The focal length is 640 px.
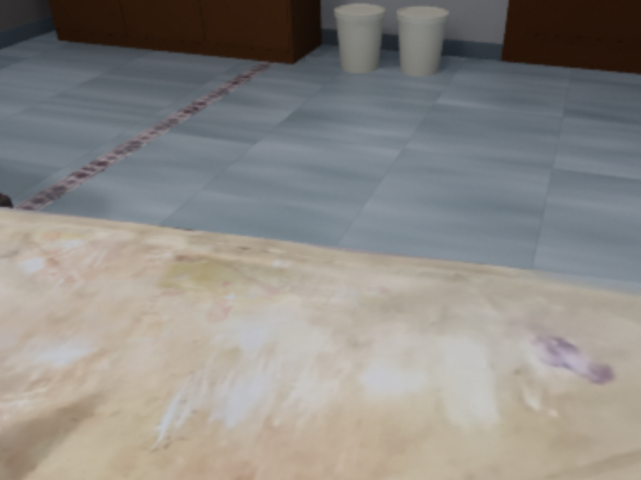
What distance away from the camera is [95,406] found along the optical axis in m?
0.45

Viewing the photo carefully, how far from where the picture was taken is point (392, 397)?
444mm

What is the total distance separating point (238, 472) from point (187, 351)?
12.9cm

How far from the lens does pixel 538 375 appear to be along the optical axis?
458mm

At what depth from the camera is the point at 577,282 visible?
56.2cm

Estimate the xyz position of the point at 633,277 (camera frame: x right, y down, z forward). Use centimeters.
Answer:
(92.2, 11.5, 182.2)

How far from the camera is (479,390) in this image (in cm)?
44.6

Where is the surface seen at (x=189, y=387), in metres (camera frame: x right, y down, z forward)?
(-0.094, 0.109, 0.461)

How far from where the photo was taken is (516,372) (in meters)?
0.46

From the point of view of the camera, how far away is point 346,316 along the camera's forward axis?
52.8 centimetres

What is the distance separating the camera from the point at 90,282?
584mm

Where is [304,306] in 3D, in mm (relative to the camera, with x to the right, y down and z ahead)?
(-12, 59, 543)

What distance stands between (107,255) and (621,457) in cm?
47.6

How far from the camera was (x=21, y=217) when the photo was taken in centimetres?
69.4

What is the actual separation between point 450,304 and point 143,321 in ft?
0.84
